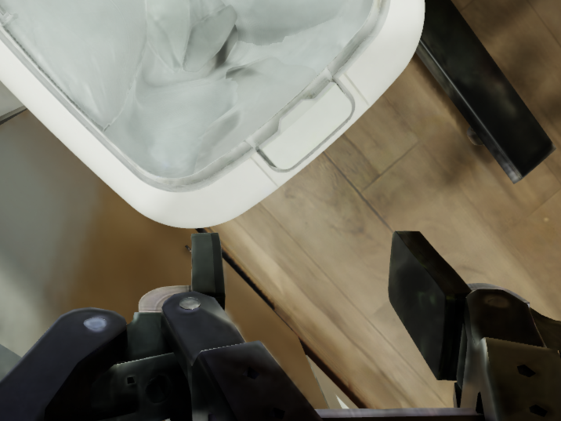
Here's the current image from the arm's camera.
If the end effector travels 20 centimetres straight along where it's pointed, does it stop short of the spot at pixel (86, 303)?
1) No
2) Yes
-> 2)
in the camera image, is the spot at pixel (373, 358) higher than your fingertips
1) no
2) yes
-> 1)
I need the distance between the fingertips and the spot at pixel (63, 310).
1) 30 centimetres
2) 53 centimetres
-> 1)
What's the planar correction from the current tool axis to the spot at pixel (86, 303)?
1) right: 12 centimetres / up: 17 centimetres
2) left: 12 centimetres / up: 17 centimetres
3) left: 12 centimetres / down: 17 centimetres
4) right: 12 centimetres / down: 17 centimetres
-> 3)
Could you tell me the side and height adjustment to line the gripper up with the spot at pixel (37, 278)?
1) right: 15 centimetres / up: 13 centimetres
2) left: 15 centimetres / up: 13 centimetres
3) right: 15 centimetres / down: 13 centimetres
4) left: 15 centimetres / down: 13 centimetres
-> 4)
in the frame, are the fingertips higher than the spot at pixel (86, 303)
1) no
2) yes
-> 2)
